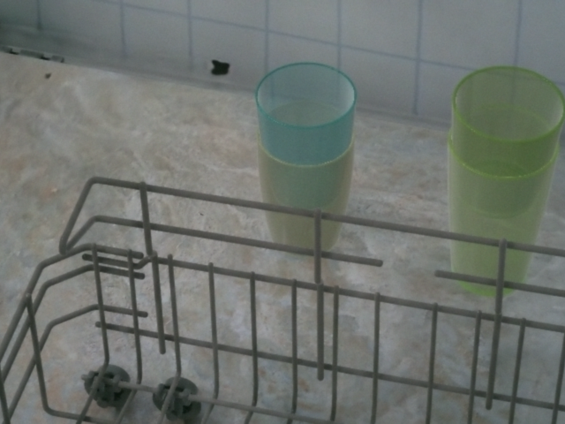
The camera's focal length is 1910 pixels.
Is the clear teal cup seen at (302,104) at less than 1 m from the camera? True or false?
false
Tell me how far into the scene the surface at (272,408) sits, measured from the camera. Report lengths in meters.
1.42
Tell me the distance between the camera and the clear green cup seen at (507,99). Report lengths in meters.
1.44
Estimate the true distance between the clear green cup seen at (507,99) and the grey wire dish rack seen at (184,404). Report lengths in meters.
0.33
